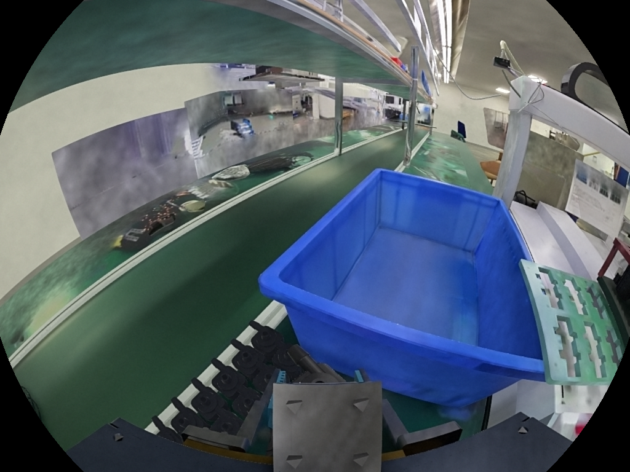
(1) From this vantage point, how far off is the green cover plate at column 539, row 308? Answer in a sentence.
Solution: From the lens, the green cover plate at column 539, row 308 is about 15.9 cm away.
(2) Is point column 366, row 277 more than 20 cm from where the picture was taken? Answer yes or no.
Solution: Yes.
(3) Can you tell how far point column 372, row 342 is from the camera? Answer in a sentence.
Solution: In this image, the depth of point column 372, row 342 is roughly 21.5 cm.
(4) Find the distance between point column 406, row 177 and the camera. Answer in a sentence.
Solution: Point column 406, row 177 lies at roughly 53.5 cm from the camera.
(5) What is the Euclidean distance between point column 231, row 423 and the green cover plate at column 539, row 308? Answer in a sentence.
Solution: The Euclidean distance from point column 231, row 423 to the green cover plate at column 539, row 308 measures 38.4 cm.
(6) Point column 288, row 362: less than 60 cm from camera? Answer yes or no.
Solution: Yes.
